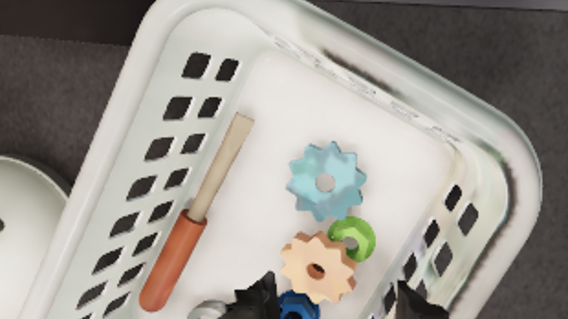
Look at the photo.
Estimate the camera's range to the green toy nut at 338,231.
Around 33.1 centimetres.

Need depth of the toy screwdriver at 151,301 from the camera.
Around 36.3 centimetres.

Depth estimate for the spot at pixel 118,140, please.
Around 25.1 centimetres.

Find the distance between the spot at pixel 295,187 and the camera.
Around 33.7 centimetres.

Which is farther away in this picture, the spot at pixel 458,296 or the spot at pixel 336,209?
The spot at pixel 336,209.

